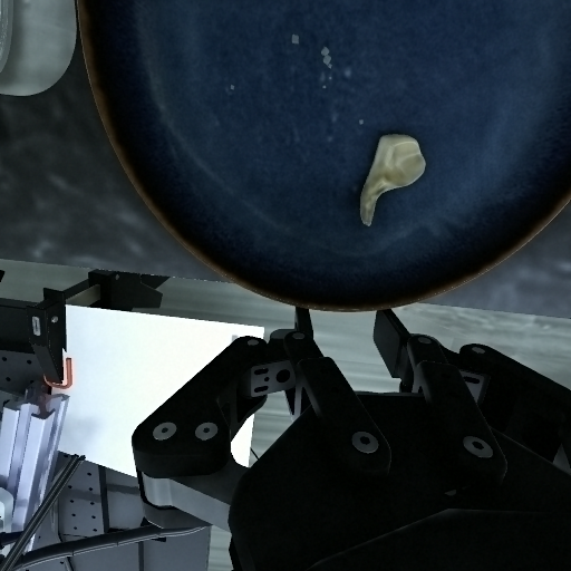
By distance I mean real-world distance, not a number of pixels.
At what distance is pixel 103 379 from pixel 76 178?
0.767ft

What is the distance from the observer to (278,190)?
0.493 ft

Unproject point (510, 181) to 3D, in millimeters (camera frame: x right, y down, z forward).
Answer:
(108, -50, 145)

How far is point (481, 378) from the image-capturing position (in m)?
0.11

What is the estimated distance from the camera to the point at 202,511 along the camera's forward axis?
70mm

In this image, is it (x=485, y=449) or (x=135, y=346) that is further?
(x=135, y=346)

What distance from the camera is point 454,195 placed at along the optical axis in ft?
0.49

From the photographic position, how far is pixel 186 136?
143mm

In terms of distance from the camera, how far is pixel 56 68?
0.839 ft

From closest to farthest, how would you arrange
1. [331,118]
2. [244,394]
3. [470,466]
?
[470,466]
[244,394]
[331,118]

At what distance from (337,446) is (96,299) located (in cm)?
35.9

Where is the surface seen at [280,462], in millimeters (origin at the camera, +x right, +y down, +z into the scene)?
(-1, 41, 70)

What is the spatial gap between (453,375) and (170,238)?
14.7cm

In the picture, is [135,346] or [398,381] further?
[398,381]

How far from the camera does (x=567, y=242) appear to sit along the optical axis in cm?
16.4

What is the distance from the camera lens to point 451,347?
115.6 cm

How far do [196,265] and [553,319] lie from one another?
1411mm
